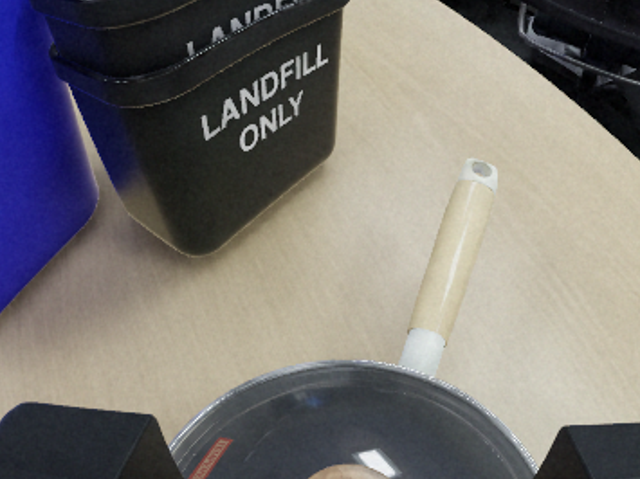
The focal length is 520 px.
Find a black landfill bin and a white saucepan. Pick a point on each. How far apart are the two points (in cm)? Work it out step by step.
Black landfill bin: at (210, 121), depth: about 27.4 cm
White saucepan: at (442, 296), depth: about 25.6 cm
Difference across the image: about 16.0 cm
Depth difference = 27.4 - 25.6 = 1.8 cm
Total distance = sqrt(difference across the image^2 + depth difference^2) = sqrt(16.0^2 + 1.8^2) = 16.1 cm
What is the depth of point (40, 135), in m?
0.300
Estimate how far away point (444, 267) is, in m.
0.263
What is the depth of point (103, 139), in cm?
29.3
